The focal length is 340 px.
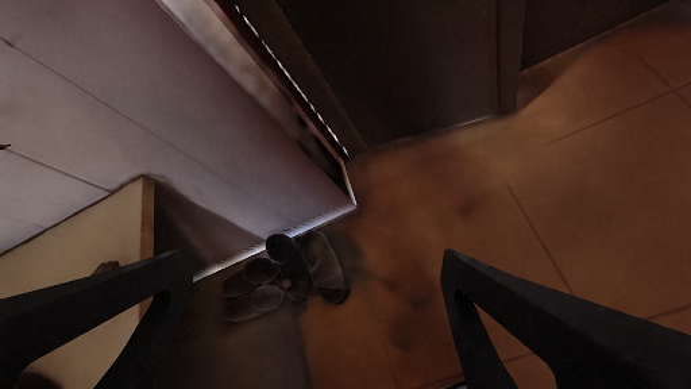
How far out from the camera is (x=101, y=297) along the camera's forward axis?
0.078 m

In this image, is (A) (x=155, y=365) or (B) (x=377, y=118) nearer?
(A) (x=155, y=365)

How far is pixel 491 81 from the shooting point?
3.150 feet

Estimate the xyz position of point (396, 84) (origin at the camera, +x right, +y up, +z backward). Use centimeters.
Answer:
(14.2, 30.9, -94.8)

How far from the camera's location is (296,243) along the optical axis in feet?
3.854

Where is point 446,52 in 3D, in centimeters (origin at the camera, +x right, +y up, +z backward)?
(25.6, 36.2, -85.7)

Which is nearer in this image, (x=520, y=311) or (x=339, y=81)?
(x=520, y=311)

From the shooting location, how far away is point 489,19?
778 millimetres

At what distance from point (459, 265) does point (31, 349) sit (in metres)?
0.100

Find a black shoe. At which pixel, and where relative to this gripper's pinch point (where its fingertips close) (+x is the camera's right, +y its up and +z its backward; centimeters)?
(284, 254), offset (-18.7, -16.8, -96.5)

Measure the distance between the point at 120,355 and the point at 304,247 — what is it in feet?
3.327

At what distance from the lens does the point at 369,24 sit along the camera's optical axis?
0.772 m

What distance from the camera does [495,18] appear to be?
776mm

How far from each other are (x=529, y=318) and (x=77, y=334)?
0.093 metres

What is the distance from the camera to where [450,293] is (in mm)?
110

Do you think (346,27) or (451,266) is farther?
(346,27)

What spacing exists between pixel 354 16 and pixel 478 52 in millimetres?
342

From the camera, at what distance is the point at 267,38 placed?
78.3cm
